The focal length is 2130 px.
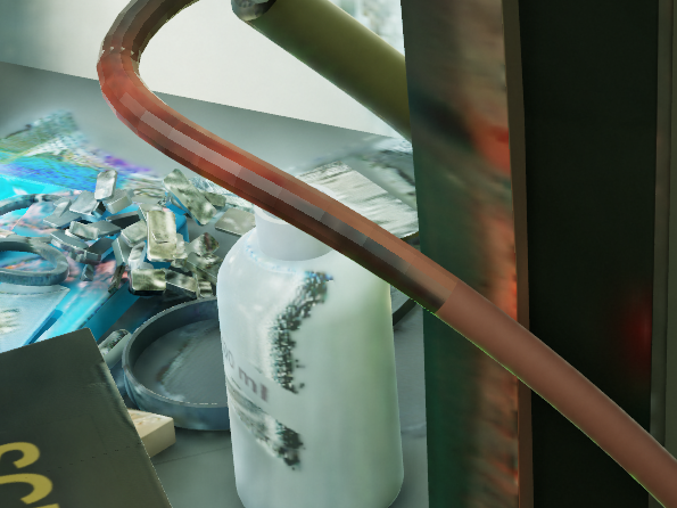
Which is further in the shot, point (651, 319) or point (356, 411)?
point (356, 411)

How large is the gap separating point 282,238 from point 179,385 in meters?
0.092

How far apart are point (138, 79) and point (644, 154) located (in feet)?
0.207

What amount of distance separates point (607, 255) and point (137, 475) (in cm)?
19.2

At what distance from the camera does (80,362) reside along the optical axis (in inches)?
18.93

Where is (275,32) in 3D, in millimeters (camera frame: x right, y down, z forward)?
(-9, -32, 307)

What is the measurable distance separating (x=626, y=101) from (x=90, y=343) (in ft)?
0.811

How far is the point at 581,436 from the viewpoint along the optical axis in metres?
0.285

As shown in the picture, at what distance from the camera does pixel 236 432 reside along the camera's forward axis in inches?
18.77

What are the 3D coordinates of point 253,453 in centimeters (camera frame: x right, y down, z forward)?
(-1.9, 4.4, 47.3)

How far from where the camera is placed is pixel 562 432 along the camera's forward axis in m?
0.286

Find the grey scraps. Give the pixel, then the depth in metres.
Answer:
[81,234], 0.560 metres

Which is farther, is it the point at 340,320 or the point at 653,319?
the point at 340,320

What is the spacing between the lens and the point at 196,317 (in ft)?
1.817

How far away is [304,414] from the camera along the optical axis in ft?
1.512

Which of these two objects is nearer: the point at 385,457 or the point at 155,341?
the point at 385,457

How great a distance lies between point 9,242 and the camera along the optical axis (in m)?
0.578

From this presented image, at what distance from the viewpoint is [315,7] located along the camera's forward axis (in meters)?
0.309
